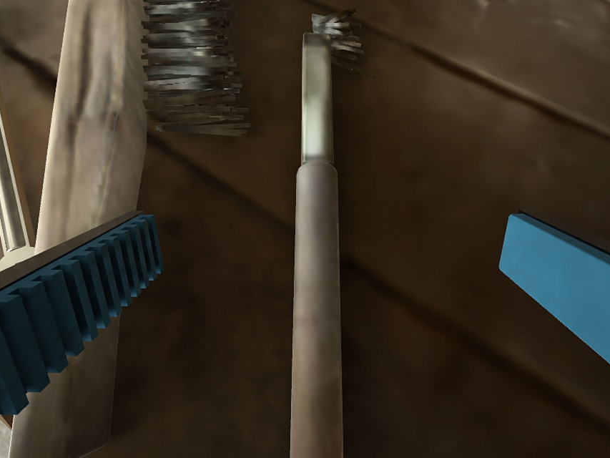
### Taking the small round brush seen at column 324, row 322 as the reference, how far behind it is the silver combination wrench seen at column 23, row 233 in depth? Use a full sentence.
The front-to-back separation from the small round brush seen at column 324, row 322 back to the silver combination wrench seen at column 23, row 233 is 2.5 centimetres.

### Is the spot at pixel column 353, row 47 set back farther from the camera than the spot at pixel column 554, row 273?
Yes

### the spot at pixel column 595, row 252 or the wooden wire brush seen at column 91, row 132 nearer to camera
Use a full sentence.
For the spot at pixel column 595, row 252 versus the wooden wire brush seen at column 91, row 132, closer to the camera is the spot at pixel column 595, row 252.

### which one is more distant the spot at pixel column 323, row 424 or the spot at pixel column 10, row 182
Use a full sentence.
Of the spot at pixel column 323, row 424 and the spot at pixel column 10, row 182, the one with the larger depth is the spot at pixel column 10, row 182.

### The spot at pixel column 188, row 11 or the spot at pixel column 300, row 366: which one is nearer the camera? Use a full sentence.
In the comparison between the spot at pixel column 188, row 11 and the spot at pixel column 300, row 366, the closer to the camera is the spot at pixel column 300, row 366.

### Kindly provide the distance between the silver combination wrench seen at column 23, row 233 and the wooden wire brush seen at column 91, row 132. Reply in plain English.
Straight-line distance, the silver combination wrench seen at column 23, row 233 to the wooden wire brush seen at column 91, row 132: 4.9 centimetres.

